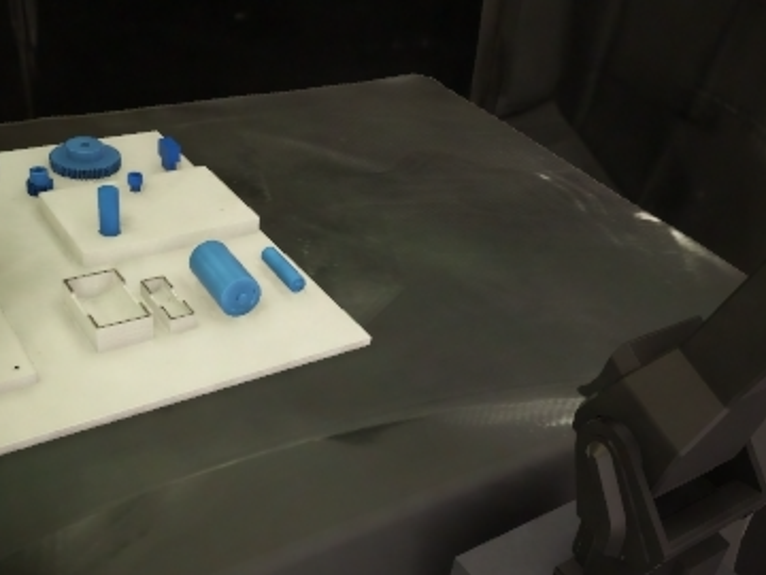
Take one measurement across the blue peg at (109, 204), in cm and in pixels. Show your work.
True size: about 3.9 cm
Edges: (109, 185), (109, 236)
Size in the image = 236 - 185 = 51 px
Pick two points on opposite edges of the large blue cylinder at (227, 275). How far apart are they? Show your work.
True size: about 3.2 cm
Edges: (208, 291), (242, 264)
Size in the image = sqrt((242 - 208)^2 + (291 - 264)^2) = 43 px
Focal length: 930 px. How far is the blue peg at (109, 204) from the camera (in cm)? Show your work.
Depth = focal length * true size / size in the image = 930 * 3.9 / 51 = 71.1 cm
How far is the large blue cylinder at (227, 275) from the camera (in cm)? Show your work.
Depth = focal length * true size / size in the image = 930 * 3.2 / 43 = 69.2 cm
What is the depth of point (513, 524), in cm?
62.4
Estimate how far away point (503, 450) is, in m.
0.599
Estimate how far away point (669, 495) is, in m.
0.483
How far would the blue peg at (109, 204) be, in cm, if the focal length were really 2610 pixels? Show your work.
Depth = focal length * true size / size in the image = 2610 * 3.9 / 51 = 199.6 cm
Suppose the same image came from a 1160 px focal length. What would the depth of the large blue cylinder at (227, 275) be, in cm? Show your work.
Depth = focal length * true size / size in the image = 1160 * 3.2 / 43 = 86.3 cm
